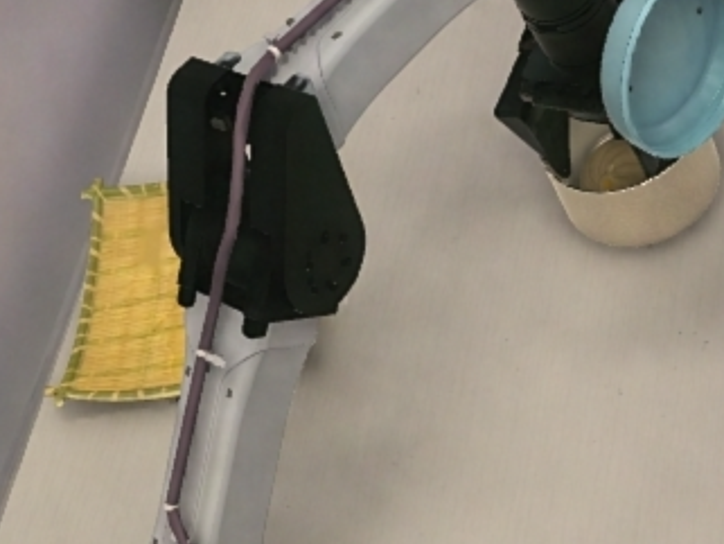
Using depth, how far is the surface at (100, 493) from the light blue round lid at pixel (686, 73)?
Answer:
55.5 centimetres
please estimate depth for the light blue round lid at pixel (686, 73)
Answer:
93.9 centimetres
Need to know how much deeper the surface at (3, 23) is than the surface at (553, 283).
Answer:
20.4 centimetres
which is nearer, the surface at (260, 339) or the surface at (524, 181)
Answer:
the surface at (260, 339)
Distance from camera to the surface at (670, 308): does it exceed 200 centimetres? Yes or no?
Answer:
no
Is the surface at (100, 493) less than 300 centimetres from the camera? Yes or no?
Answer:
yes
